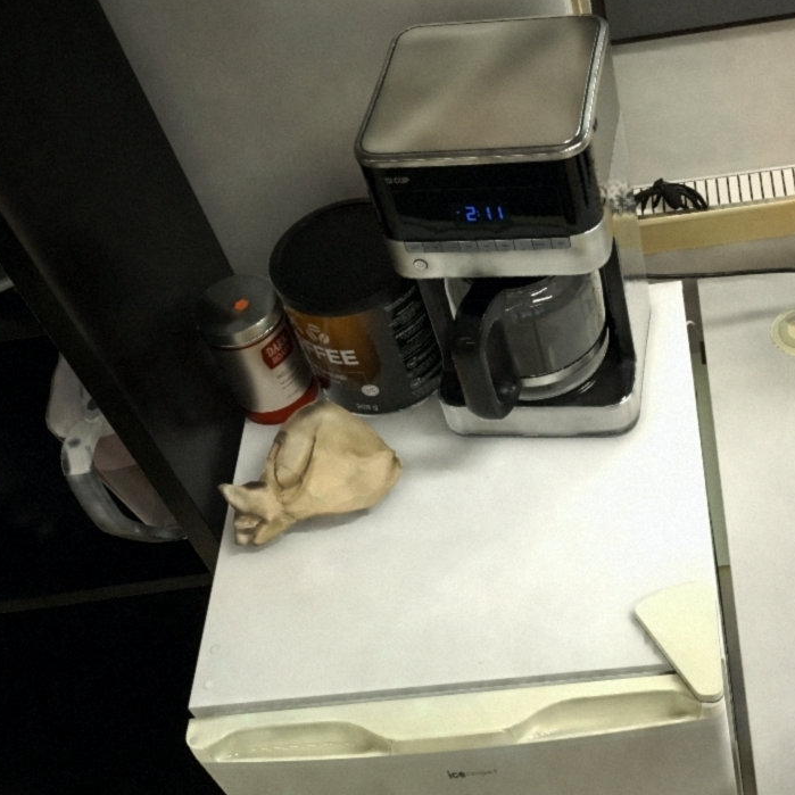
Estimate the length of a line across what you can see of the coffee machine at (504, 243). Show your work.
True size ≈ 40.7 cm
Endpoints: (470, 20), (534, 437)
Size in the image = √((534 − 470)² + (437 − 20)²) = 422 px
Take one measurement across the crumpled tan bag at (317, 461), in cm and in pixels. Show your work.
True size ≈ 16.3 cm
Endpoints: (222, 495), (383, 439)
Size in the image = √((383 − 222)² + (495 − 439)²) = 170 px
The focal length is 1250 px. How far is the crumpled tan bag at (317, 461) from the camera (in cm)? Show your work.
Depth = focal length × true size / size in the image = 1250 × 16.3 / 170 = 119.9 cm
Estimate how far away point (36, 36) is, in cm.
104.1
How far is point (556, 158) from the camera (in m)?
1.002
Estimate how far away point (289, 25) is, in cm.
121.4
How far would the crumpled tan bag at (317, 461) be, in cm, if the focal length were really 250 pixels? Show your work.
Depth = focal length × true size / size in the image = 250 × 16.3 / 170 = 24.0 cm
